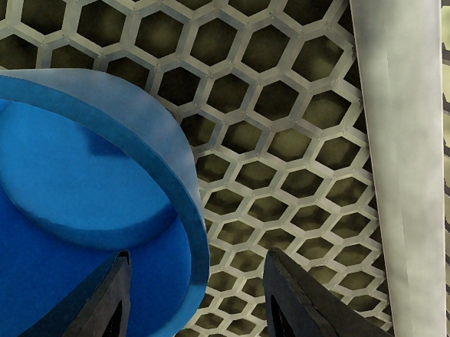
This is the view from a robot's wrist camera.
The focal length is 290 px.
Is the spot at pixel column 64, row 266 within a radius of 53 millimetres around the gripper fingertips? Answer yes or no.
No.
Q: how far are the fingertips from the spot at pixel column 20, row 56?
0.134 metres.
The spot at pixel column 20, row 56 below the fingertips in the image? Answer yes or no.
No.
